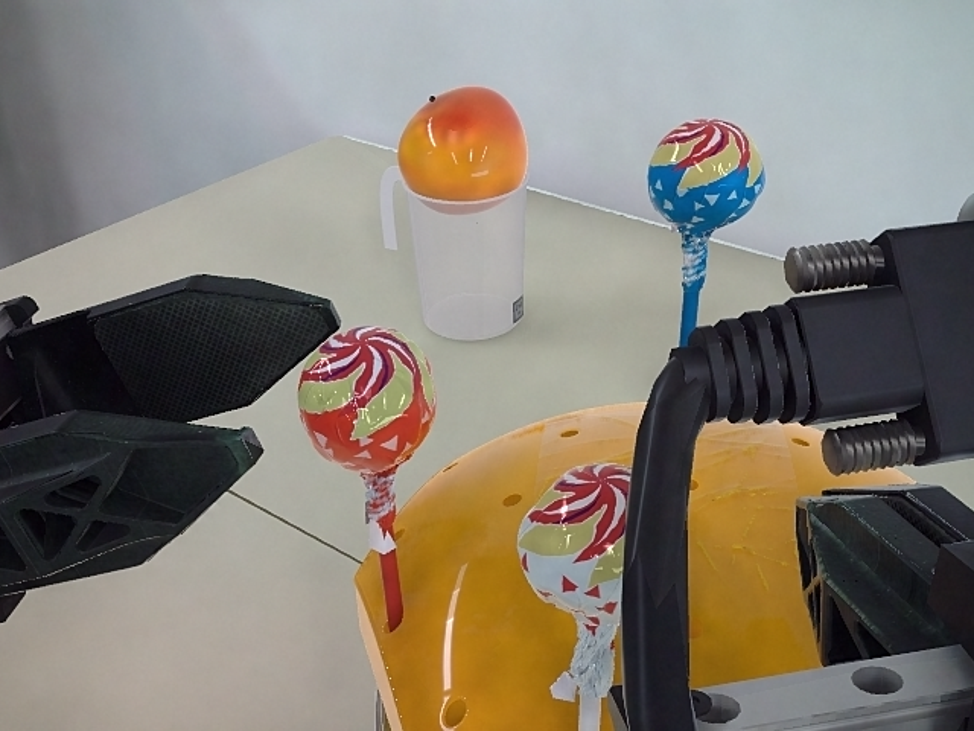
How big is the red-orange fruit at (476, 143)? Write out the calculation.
Real span ≈ 7.5 cm
Endpoints: (398, 143), (526, 143)
Span in pixels = 526 − 398 = 128 px
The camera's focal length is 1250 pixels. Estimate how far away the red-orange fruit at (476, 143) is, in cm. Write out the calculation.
Distance = focal length × real span ÷ span in pixels = 1250 × 7.5 ÷ 128 = 73.2 cm
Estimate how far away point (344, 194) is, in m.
0.991
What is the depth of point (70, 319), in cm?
26.7
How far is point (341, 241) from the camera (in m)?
0.915
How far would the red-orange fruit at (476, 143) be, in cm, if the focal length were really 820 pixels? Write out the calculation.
Distance = focal length × real span ÷ span in pixels = 820 × 7.5 ÷ 128 = 48.0 cm
